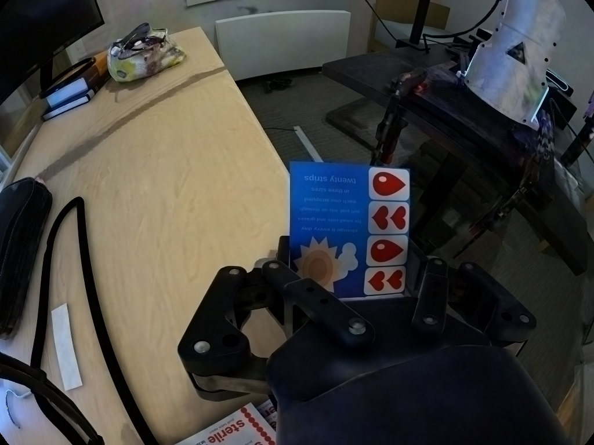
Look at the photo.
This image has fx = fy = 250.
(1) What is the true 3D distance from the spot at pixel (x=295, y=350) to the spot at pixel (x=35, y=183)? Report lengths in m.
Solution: 0.415 metres
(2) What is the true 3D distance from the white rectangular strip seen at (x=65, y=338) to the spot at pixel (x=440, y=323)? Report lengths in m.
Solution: 0.307 metres
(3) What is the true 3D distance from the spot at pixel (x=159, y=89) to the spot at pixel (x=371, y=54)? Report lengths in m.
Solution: 0.444 metres
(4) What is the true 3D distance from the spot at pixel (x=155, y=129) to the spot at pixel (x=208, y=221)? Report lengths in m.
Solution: 0.214 metres
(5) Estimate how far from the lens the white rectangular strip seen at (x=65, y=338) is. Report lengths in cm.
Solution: 15.6 centimetres
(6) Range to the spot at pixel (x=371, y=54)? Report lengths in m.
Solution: 0.430 metres
